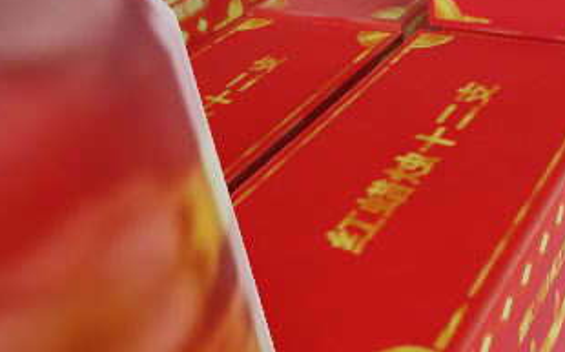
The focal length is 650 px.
please estimate depth for the spot at (547, 281)
Use millimetres.
=> about 134 mm
closest to cam between the spot at (496, 176) and the spot at (467, 309)?
=> the spot at (467, 309)
I'm checking: the spot at (520, 301) further than 200 mm from the camera? Write 1 for yes and 0 for no.
=> 0
What is the true 3D distance from the spot at (199, 53) to the spot at (534, 285) in millimetres?
=> about 133 mm
depth from camera for the spot at (534, 285)
Use millimetres.
=> about 126 mm
From this vantage point, how far off is the spot at (456, 341) in millimetres?
=> about 101 mm
i need the depth for the spot at (199, 53)
Use millimetres.
=> about 215 mm
